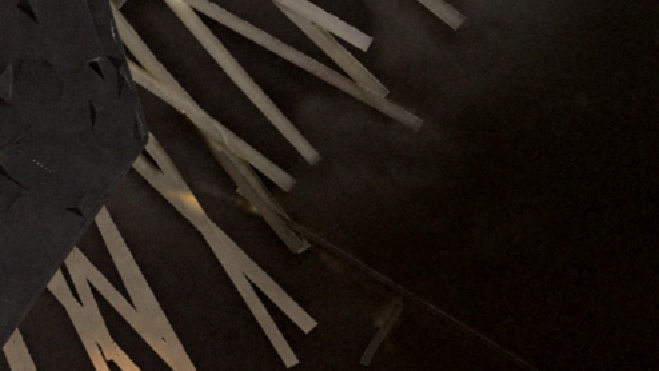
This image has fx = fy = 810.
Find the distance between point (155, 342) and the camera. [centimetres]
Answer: 31.4
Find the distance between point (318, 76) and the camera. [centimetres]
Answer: 26.6
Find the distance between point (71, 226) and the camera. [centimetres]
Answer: 8.2
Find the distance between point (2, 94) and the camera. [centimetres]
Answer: 7.2
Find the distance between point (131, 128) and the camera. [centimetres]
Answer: 9.6
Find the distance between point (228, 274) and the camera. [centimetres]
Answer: 30.0
